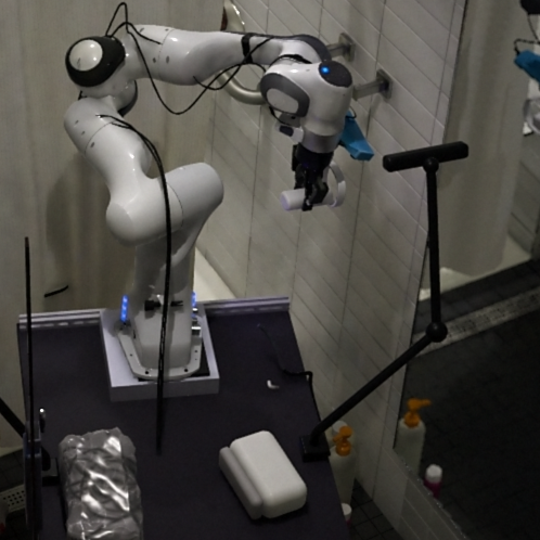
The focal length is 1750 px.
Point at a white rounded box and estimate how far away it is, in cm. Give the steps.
Pixel: (261, 457)
Opposite edges: (239, 439), (285, 512)
Size in the image = sqrt((285 - 239)^2 + (512 - 439)^2) = 86 px
True size ≈ 17.3 cm
Depth = focal length * true size / size in the image = 1750 * 17.3 / 86 = 352.0 cm
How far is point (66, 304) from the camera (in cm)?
440.2
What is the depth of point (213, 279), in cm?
503.1
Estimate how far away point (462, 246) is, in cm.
375.1
